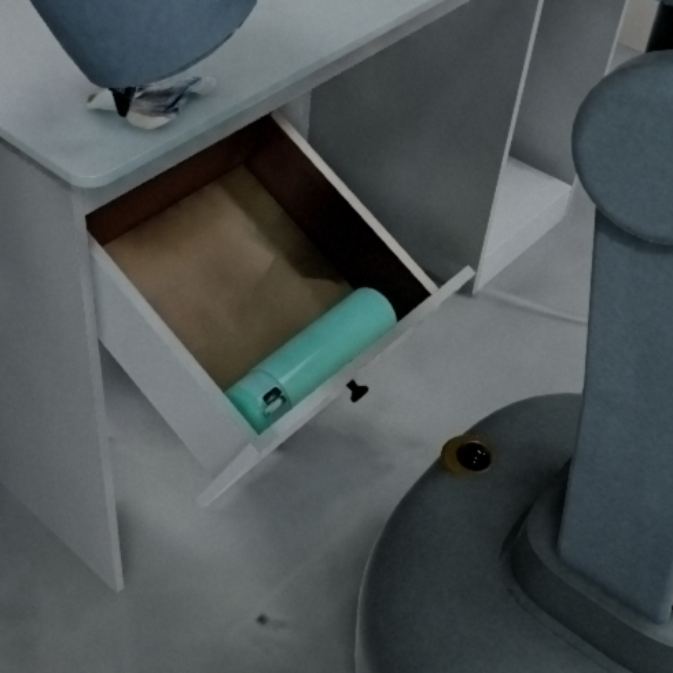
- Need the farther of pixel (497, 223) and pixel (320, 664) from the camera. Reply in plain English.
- Farther: pixel (497, 223)
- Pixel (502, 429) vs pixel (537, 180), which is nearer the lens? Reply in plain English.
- That would be pixel (502, 429).
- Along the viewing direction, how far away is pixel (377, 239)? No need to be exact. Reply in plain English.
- Its depth is about 1.2 meters.
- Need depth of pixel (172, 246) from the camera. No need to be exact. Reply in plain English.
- Depth: 1.1 meters.
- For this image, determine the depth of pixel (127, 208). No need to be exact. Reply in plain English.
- It's roughly 1.1 meters from the lens.
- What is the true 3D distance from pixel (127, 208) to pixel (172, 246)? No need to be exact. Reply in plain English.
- Roughly 0.1 meters.
